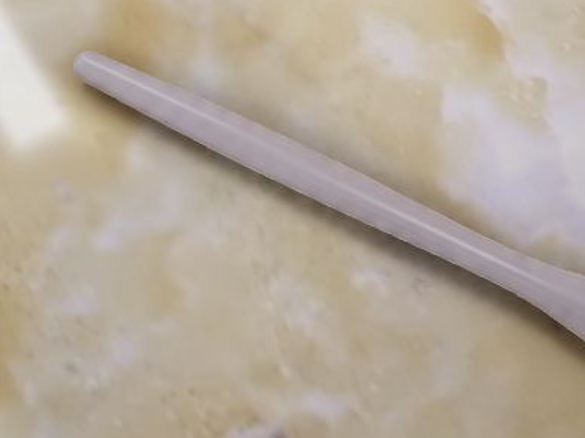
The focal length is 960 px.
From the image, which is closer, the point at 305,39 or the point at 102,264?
the point at 102,264

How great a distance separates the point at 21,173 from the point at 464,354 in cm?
11.6

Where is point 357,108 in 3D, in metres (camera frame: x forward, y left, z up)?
(0.243, -0.017, 0.028)

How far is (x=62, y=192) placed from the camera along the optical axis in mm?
237

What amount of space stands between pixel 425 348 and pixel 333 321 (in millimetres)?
22

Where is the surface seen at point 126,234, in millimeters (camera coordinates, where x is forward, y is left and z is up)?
(232, 40, -4)

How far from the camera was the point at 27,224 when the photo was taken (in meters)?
0.234

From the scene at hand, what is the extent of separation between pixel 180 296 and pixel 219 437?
0.034m

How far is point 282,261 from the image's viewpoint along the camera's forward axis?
0.749ft

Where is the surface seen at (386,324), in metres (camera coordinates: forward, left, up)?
(0.222, -0.022, -0.024)

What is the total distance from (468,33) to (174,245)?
0.095 meters

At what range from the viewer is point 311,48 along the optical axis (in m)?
0.250

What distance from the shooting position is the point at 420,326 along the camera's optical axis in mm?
222

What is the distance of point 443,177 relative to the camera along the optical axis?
9.27 inches

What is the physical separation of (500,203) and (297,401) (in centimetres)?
6.8

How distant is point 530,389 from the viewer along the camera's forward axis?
0.707 feet

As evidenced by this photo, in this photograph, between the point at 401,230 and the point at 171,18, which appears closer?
the point at 401,230

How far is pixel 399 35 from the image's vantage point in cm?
25.1

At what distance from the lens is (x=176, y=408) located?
0.216 meters

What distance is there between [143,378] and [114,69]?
0.256 ft

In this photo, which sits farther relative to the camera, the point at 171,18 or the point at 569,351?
the point at 171,18
